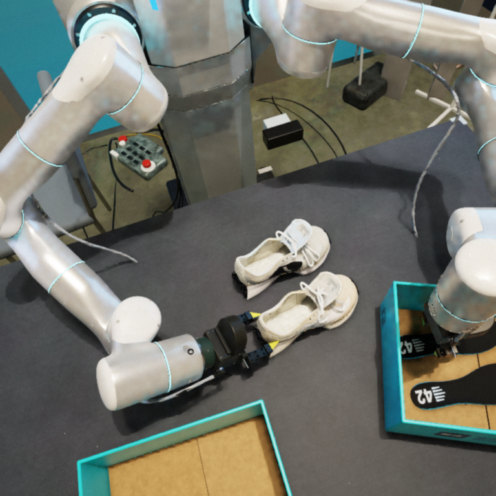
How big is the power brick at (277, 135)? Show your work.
True size ≈ 25.3 cm
Edges: (263, 140), (302, 128)
Size in the image = √((302 − 263)² + (140 − 128)²) = 41 px
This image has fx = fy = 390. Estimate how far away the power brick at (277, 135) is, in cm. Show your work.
Distance from the camera = focal length × true size ÷ size in the image = 390 × 25.3 ÷ 41 = 240.7 cm
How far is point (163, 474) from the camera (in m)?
0.842
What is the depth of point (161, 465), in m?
0.850
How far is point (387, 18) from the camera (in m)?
0.767
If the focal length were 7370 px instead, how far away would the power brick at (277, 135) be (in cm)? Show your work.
Distance from the camera = focal length × true size ÷ size in the image = 7370 × 25.3 ÷ 41 = 4547.8 cm
